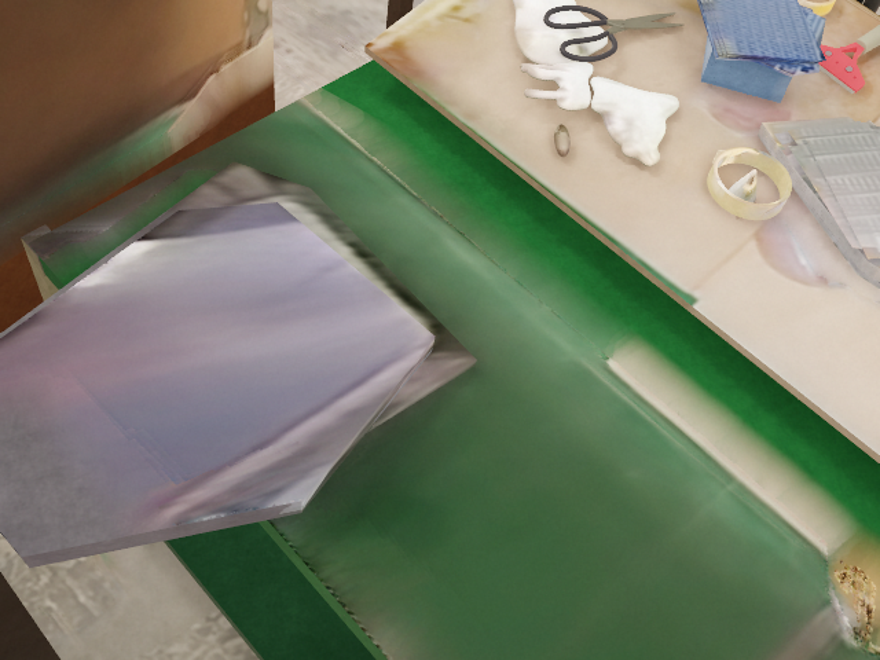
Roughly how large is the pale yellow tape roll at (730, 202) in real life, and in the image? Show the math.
Actual span ≈ 9.8 cm
Opposite edges: (710, 170), (788, 196)
Span in pixels = √((788 − 710)² + (196 − 170)²) = 82 px
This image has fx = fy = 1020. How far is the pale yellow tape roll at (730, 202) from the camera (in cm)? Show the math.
Distance from the camera = focal length × actual span / span in pixels = 1020 × 9.8 / 82 = 121.9 cm
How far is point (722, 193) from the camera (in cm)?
124.8
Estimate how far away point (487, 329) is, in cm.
118.9
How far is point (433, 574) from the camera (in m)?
1.019
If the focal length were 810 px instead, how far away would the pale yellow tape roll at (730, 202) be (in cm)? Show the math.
Distance from the camera = focal length × actual span / span in pixels = 810 × 9.8 / 82 = 96.8 cm
